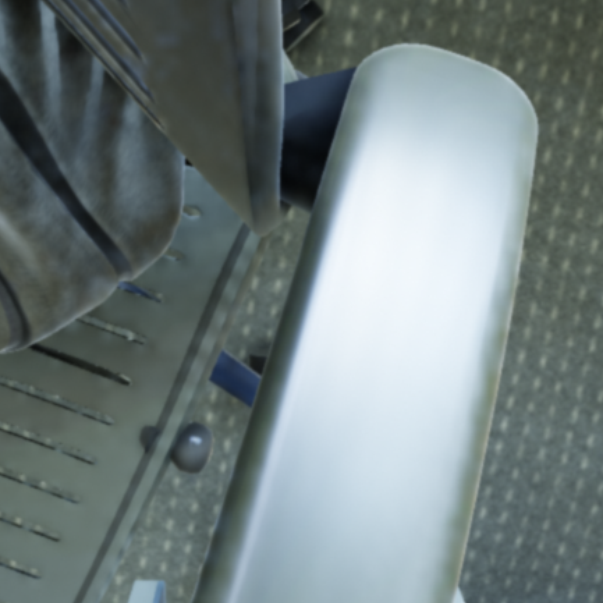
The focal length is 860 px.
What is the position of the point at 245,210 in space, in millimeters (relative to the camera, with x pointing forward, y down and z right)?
(233, -24, -15)

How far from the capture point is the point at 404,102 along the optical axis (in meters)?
0.22

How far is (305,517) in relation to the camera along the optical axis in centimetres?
16.6

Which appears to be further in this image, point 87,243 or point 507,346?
point 507,346

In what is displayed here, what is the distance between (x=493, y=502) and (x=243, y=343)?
34.2cm

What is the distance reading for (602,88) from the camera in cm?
91.2

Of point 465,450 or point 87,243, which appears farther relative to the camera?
point 87,243

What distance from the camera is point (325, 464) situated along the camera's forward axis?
0.561ft

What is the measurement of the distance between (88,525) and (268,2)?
41.5cm

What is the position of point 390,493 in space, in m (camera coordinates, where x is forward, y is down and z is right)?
(0.171, 0.038, 0.018)

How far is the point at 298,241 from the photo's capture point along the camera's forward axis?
0.93 meters

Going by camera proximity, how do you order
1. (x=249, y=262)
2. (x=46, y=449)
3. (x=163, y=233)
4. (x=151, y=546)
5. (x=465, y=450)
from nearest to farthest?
1. (x=465, y=450)
2. (x=163, y=233)
3. (x=249, y=262)
4. (x=46, y=449)
5. (x=151, y=546)

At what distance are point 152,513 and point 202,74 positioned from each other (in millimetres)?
880

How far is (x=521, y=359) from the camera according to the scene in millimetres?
957

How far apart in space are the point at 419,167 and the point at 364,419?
0.07 metres

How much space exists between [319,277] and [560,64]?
0.80m

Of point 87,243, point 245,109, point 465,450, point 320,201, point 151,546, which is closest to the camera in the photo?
point 245,109

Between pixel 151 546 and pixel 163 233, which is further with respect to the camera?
pixel 151 546

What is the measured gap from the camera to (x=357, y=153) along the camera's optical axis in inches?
8.29

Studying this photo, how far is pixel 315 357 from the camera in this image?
0.18 m

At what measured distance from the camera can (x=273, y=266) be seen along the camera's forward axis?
933 mm

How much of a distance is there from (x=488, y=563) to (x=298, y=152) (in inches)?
33.52

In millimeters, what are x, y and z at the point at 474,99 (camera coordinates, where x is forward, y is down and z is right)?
(228, -53, 45)
